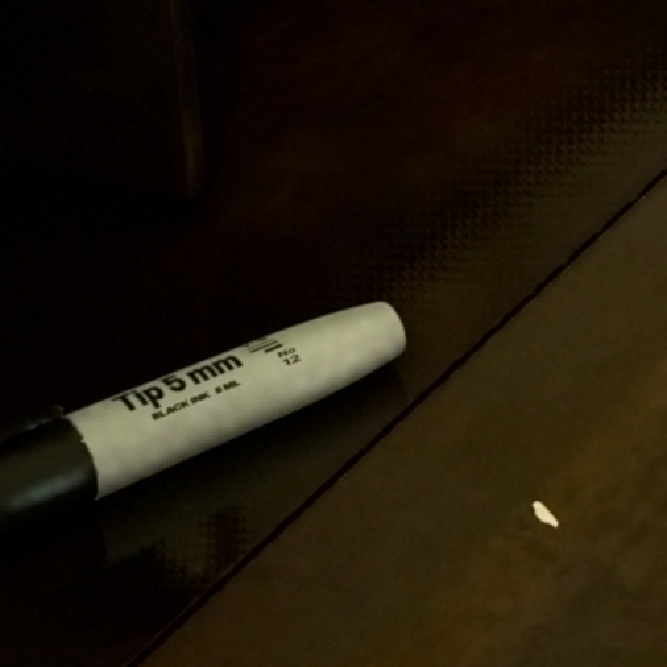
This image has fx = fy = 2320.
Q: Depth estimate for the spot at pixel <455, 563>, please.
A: Approx. 20.4 inches.
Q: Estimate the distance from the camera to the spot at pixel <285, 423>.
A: Approx. 21.8 inches.
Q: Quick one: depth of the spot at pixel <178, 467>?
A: Approx. 21.4 inches.
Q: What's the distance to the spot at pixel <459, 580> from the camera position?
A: Approx. 20.3 inches.
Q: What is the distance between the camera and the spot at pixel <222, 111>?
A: Approx. 26.4 inches.
